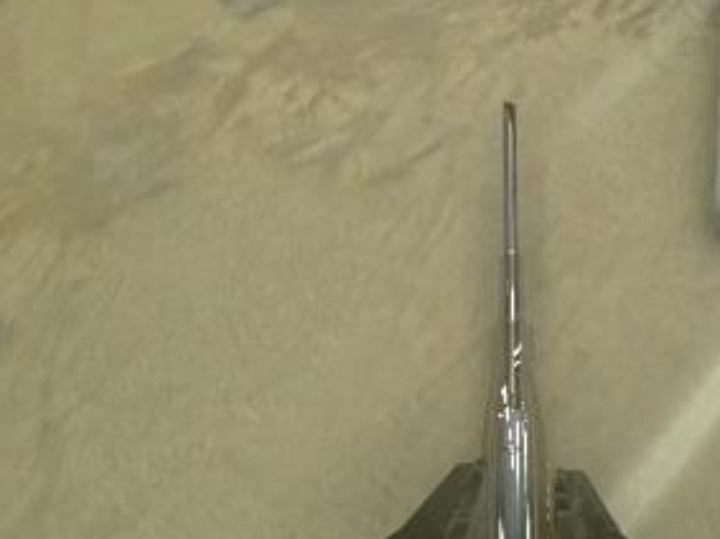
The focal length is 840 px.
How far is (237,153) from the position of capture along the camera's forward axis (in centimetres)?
22.5

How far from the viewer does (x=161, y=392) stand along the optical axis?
18.6 centimetres

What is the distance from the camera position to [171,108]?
24.3cm

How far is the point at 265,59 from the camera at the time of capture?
9.73 inches

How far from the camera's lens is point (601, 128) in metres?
0.206

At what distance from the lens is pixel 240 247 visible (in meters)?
0.206

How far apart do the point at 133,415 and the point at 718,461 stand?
12.7 cm

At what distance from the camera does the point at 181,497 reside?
0.170 meters

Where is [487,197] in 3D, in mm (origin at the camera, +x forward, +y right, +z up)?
(199, 30, 18)

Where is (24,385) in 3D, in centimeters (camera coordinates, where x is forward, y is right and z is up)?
(19.6, -8.4, -2.6)

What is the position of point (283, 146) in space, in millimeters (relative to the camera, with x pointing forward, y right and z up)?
(223, -21, 33)

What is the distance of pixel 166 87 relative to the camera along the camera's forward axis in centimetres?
25.0

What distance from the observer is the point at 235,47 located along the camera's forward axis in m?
0.254

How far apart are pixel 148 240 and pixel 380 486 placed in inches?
3.67
